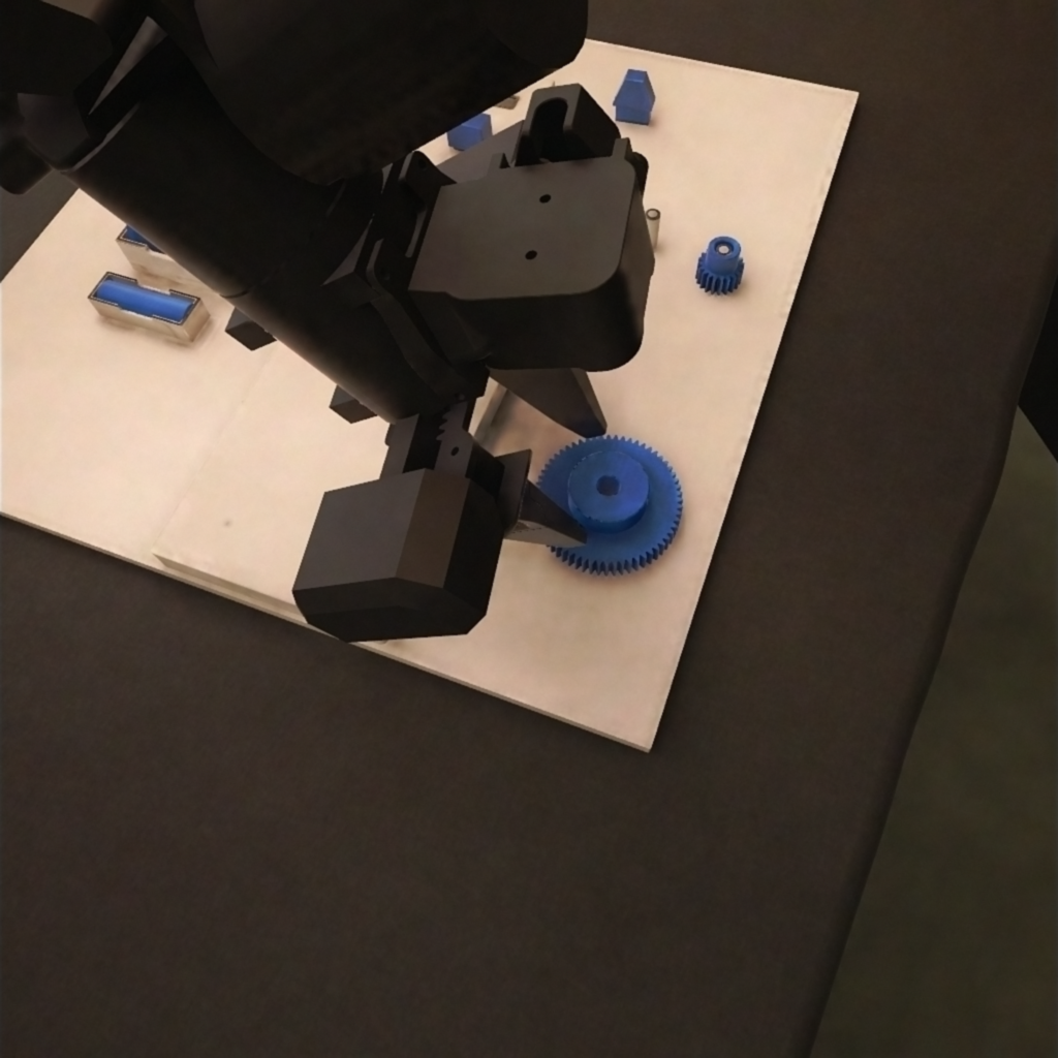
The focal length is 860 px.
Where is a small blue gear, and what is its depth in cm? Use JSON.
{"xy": [727, 277], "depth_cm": 40.6}
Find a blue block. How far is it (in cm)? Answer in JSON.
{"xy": [632, 92], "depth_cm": 45.3}
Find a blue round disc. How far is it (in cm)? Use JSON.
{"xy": [626, 473], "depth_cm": 35.0}
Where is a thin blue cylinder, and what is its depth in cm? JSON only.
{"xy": [148, 300], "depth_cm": 41.2}
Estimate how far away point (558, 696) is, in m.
0.331
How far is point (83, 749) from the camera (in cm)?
33.8
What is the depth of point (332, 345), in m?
0.239
